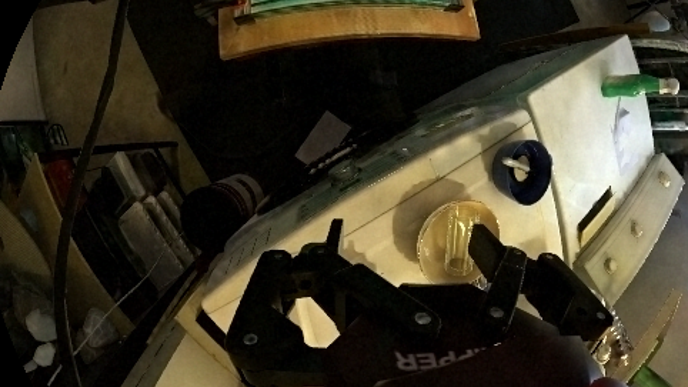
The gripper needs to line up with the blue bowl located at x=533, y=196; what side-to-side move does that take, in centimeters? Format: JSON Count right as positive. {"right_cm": 26.4}
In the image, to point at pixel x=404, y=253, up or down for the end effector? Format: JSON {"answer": "down"}
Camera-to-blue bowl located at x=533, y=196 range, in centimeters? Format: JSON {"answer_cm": 38.9}
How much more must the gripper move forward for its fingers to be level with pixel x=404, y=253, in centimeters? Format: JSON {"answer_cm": 19.9}
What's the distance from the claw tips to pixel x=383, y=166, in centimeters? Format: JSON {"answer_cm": 24.5}
